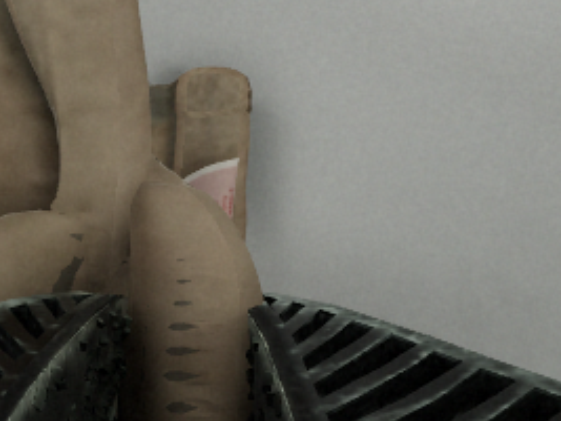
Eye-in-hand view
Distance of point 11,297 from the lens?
6 cm
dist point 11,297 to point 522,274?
14 cm
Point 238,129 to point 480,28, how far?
7 cm
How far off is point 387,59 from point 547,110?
4 cm
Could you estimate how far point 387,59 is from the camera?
19 cm
